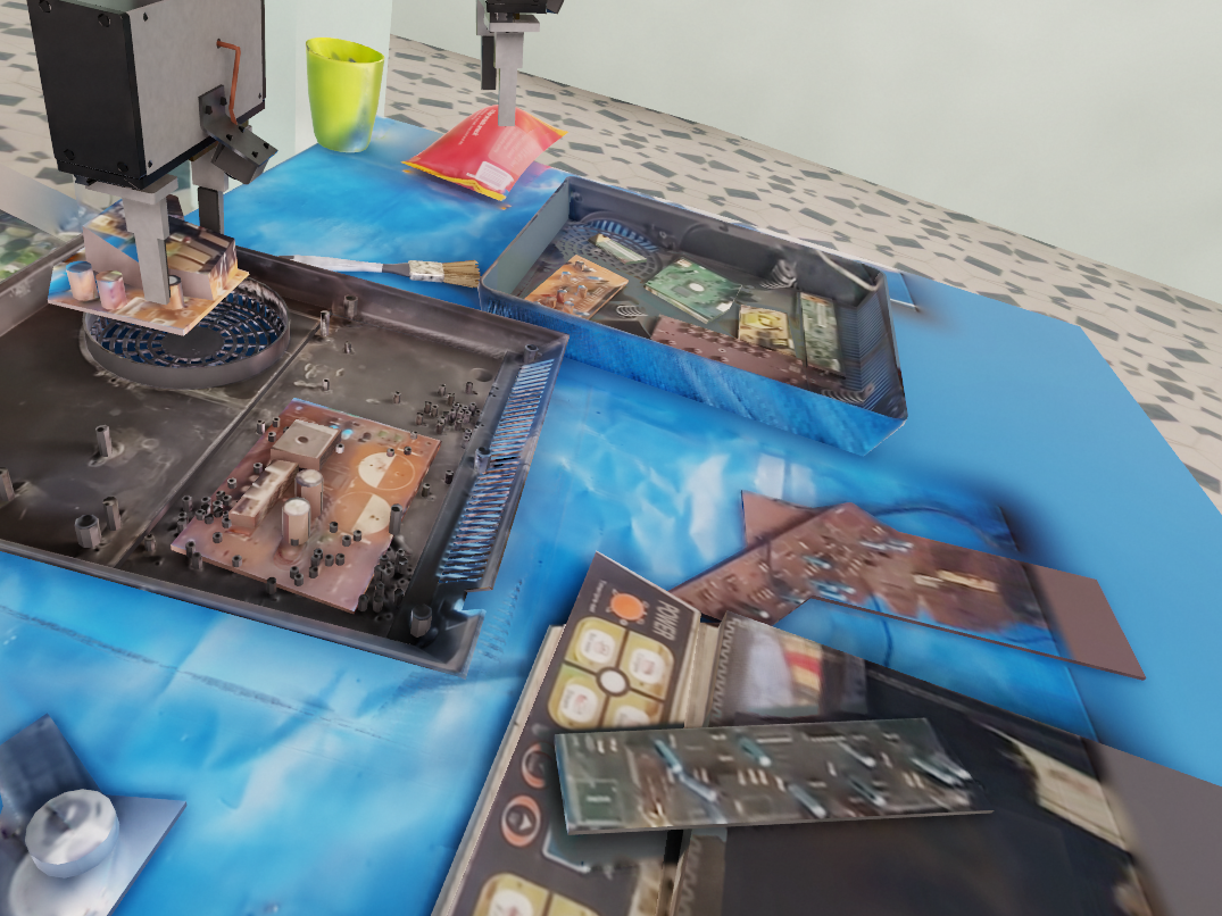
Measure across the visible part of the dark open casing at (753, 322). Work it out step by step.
True span ≈ 35.2 cm
Edges: (510, 242), (901, 372)
Apparent span = √((901 − 510)² + (372 − 242)²) = 412 px
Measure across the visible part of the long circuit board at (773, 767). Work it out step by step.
True span ≈ 4.5 cm
Edges: (771, 725), (776, 823)
Apparent span = √((776 − 771)² + (823 − 725)²) = 98 px
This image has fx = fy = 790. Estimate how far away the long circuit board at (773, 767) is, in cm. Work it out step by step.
Depth = focal length × true span / apparent span = 790 × 4.5 / 98 = 36.3 cm
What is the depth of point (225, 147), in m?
0.450
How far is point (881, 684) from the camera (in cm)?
40.9
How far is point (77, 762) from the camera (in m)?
0.320
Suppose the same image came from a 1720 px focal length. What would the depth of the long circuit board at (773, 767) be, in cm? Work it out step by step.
Depth = focal length × true span / apparent span = 1720 × 4.5 / 98 = 79.0 cm
